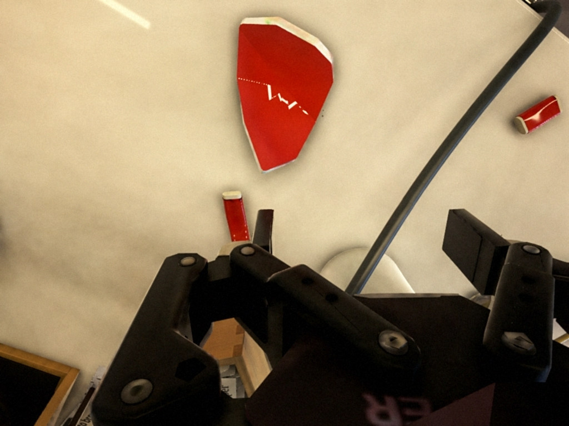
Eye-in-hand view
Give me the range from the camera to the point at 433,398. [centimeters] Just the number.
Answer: 6.6
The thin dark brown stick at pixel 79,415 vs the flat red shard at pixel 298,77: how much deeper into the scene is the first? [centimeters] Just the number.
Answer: 7.8
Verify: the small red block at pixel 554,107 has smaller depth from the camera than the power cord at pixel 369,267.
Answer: No
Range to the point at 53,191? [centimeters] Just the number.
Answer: 28.5
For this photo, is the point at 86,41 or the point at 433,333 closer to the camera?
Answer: point at 433,333
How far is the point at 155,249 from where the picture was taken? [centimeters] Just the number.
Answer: 30.9
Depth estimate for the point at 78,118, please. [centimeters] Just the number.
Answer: 26.4
